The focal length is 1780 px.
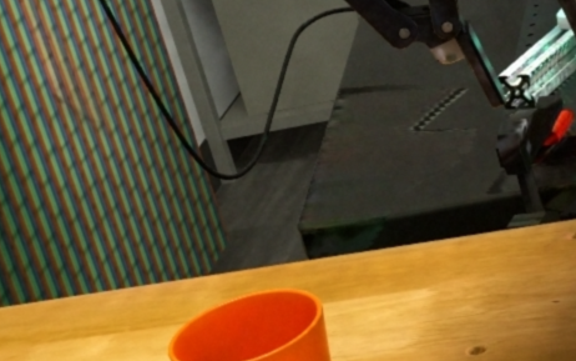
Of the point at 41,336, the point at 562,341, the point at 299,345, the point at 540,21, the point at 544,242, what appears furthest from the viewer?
the point at 540,21

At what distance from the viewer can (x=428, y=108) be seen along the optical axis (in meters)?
1.377

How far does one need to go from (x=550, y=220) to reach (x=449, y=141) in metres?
0.158

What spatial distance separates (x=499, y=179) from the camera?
1.203 m

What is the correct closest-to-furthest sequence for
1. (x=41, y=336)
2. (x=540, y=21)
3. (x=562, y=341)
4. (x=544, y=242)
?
(x=562, y=341), (x=544, y=242), (x=41, y=336), (x=540, y=21)

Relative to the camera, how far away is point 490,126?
130.0 cm

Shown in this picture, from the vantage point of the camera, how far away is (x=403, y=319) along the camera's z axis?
1.014m

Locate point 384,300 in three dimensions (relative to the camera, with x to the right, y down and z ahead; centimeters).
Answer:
(5.7, 7.0, 104.4)

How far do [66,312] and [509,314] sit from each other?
32.7 cm

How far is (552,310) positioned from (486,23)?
0.602 m

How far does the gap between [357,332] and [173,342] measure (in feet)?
0.576

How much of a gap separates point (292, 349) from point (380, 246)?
15.19 inches

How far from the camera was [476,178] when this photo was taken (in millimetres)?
1216

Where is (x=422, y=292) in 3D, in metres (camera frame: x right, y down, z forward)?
(0.078, 0.066, 1.039)

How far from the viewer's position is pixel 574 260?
1020mm

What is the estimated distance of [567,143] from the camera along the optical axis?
3.933 feet

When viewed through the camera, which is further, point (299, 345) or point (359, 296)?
point (359, 296)

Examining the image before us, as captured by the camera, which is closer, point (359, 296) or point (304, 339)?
point (304, 339)

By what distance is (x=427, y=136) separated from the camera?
1.319m

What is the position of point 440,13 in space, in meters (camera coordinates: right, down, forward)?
(0.067, -0.074, 0.783)

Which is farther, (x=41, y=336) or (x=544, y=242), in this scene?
(x=41, y=336)

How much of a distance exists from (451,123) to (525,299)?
35.5 centimetres

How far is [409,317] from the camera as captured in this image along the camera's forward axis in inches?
39.88
